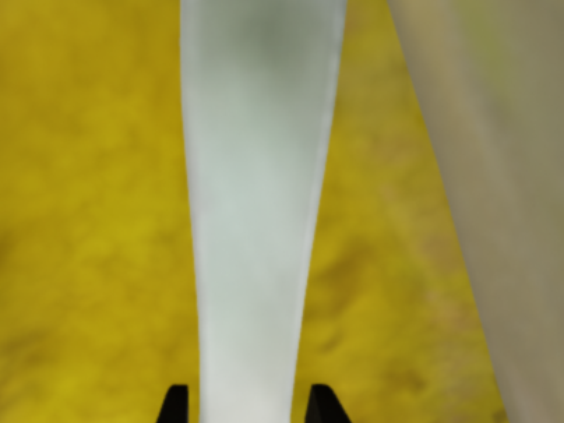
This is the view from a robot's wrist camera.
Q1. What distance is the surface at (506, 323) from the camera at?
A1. 9.4 cm from the camera.

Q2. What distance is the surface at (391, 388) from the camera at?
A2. 13.1 cm from the camera.

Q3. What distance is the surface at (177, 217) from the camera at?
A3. 10.0 cm from the camera.

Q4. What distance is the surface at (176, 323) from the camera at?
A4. 11.5 cm from the camera.

